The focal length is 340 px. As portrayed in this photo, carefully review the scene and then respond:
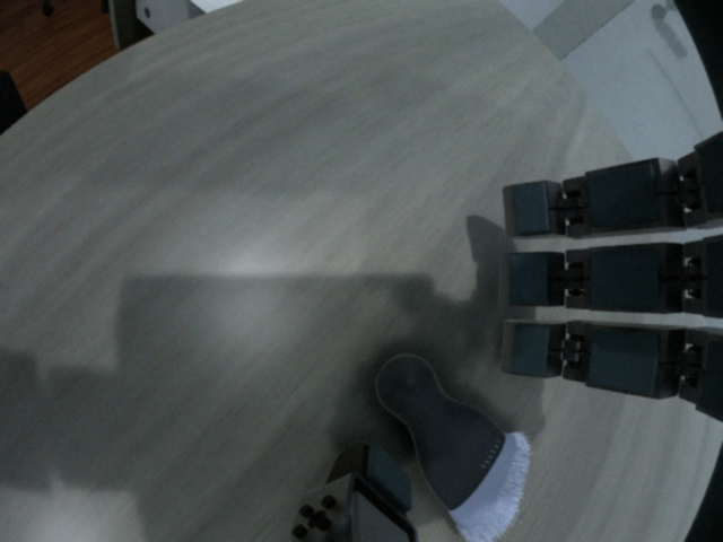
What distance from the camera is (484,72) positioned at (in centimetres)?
22.9

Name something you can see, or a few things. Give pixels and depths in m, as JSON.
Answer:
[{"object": "brush", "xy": [451, 442], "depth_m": 0.119}]

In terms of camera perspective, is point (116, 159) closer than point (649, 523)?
Yes

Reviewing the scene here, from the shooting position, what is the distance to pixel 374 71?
179 mm

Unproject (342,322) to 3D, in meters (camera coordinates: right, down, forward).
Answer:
(-0.007, 0.020, 0.133)

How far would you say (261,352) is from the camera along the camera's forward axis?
11.7 centimetres

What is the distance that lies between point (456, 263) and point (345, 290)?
0.06 meters

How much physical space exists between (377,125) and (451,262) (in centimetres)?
8.0

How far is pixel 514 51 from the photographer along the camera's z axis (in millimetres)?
273

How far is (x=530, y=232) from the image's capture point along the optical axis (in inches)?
5.36

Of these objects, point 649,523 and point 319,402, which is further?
point 649,523

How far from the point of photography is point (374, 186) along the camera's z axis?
0.15m

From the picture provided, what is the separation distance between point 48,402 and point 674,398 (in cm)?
51.7

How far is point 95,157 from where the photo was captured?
10.7 cm

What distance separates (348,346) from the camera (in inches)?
5.15

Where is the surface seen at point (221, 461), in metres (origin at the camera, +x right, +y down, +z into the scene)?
(-0.049, 0.067, 0.101)

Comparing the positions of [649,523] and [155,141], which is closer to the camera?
[155,141]

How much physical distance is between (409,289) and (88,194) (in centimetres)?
14.3
